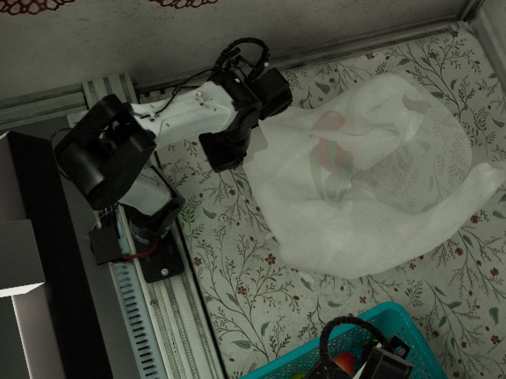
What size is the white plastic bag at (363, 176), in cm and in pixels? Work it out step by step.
Physical size ≈ 36.3 cm
Edge pixels: (265, 220), (464, 132)
Size in pixels = √((464 − 265)² + (220 − 132)²) = 218 px
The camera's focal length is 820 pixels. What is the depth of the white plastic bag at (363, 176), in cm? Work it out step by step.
Distance from the camera = focal length × physical size ÷ size in pixels = 820 × 36.3 ÷ 218 = 136.5 cm
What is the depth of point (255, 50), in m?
1.646
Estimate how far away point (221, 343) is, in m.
1.391
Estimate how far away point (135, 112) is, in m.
1.057
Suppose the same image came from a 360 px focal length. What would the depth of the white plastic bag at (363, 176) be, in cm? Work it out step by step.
Distance from the camera = focal length × physical size ÷ size in pixels = 360 × 36.3 ÷ 218 = 59.9 cm
